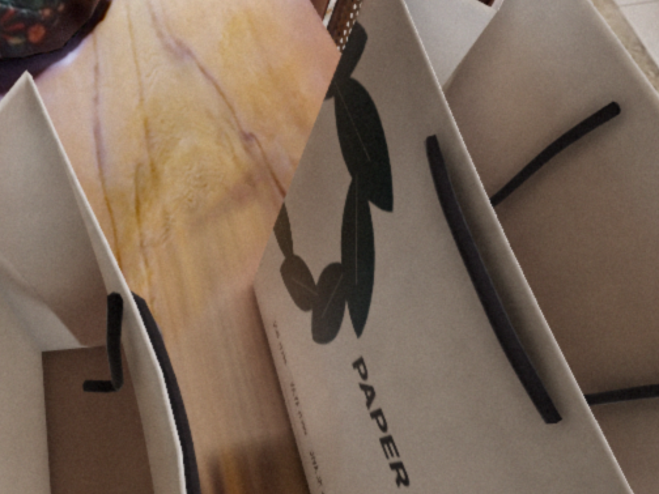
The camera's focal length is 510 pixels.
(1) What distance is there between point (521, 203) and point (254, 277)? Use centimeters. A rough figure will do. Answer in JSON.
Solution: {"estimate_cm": 23}
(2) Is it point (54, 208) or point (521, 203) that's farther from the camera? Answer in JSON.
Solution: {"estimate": "point (521, 203)"}
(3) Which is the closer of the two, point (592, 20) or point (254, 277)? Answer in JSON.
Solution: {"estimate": "point (592, 20)"}
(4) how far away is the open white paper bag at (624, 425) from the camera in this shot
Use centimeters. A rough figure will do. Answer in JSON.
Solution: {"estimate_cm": 23}
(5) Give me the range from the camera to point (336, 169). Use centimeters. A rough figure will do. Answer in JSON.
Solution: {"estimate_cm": 26}
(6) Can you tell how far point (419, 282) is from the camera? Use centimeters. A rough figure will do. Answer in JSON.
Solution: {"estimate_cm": 20}
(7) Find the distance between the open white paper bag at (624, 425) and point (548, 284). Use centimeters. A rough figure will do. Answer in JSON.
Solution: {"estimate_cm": 6}
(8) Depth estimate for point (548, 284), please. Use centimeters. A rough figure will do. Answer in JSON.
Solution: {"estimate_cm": 26}
